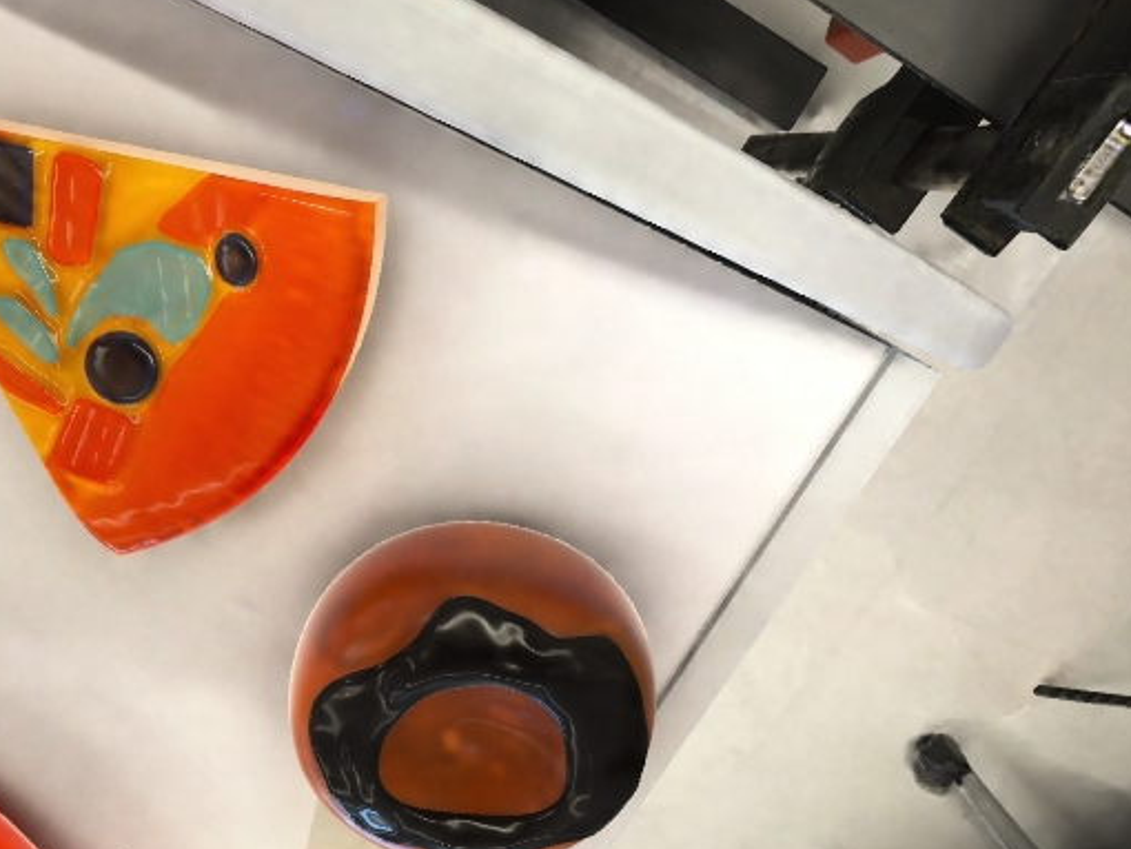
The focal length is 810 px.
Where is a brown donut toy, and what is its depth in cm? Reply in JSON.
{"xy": [520, 635], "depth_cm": 11.6}
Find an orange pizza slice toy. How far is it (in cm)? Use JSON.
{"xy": [194, 307], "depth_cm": 10.5}
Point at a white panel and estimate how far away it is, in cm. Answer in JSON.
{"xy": [564, 118], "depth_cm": 7.0}
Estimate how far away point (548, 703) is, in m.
0.12
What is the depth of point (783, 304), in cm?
12.3
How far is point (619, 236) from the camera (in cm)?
11.9
